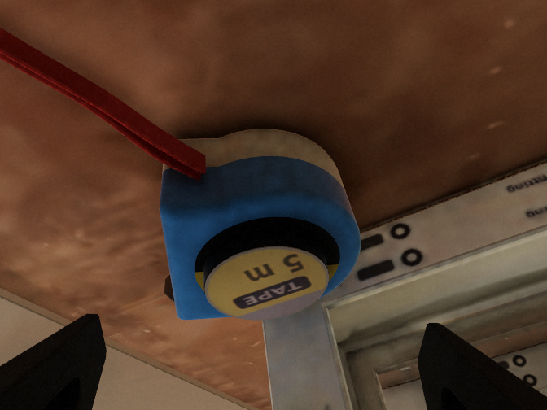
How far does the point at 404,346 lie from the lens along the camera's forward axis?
0.692 feet

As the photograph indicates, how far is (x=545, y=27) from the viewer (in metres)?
0.125

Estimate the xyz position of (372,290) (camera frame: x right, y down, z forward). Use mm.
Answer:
(36, 31, 158)

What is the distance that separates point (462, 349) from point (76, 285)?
0.154 meters

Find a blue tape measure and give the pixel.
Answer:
[278,234]

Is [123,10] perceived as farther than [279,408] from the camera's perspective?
No

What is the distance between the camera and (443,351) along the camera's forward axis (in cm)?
9.5

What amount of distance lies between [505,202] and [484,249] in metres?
0.021

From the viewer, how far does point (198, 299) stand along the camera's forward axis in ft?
0.458

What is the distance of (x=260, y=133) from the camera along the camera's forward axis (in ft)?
0.431

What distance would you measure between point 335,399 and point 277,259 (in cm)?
5.5

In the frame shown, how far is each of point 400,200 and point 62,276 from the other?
0.141 meters

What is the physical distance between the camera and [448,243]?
0.509 feet

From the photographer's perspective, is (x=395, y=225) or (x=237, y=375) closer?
(x=395, y=225)

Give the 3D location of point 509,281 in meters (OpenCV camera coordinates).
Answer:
(0.103, 0.033, 0.188)

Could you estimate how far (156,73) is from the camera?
12.0 cm

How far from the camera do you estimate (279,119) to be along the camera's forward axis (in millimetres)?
135

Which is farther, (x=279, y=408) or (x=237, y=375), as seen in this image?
(x=237, y=375)
